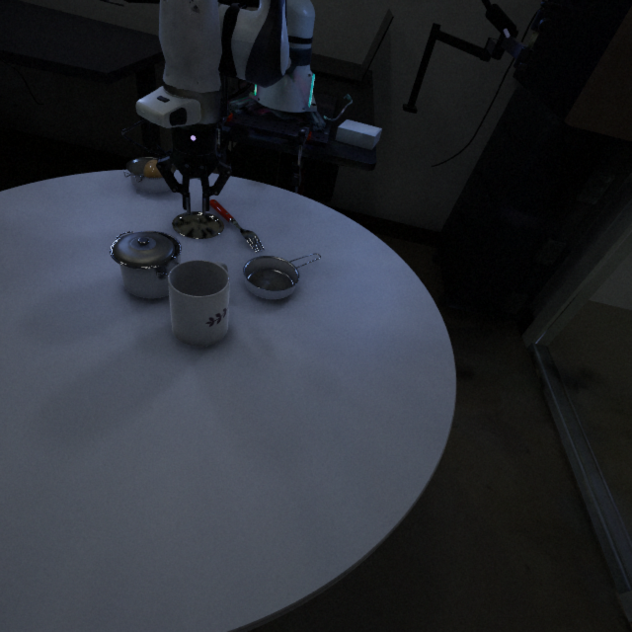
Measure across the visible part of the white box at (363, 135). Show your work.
Actual span ≈ 12.0 cm
Opposite edges: (337, 128), (379, 140)
Span in the image = √((379 - 337)² + (140 - 128)²) = 44 px
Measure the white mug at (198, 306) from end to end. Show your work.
Actual span ≈ 12.5 cm
Opposite edges: (198, 259), (198, 346)
Span in the image = 346 - 259 = 87 px
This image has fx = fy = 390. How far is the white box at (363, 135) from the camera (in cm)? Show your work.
Depth = focal length · actual span / span in the image = 390 · 12.0 / 44 = 106.4 cm
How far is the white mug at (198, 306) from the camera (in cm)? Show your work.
Depth = focal length · actual span / span in the image = 390 · 12.5 / 87 = 56.0 cm
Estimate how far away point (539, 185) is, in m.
1.437
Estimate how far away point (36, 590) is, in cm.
34.3
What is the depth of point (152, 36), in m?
1.823
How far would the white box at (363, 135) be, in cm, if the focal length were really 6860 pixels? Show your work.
Depth = focal length · actual span / span in the image = 6860 · 12.0 / 44 = 1870.9 cm
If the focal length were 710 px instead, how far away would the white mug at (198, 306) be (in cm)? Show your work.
Depth = focal length · actual span / span in the image = 710 · 12.5 / 87 = 102.0 cm
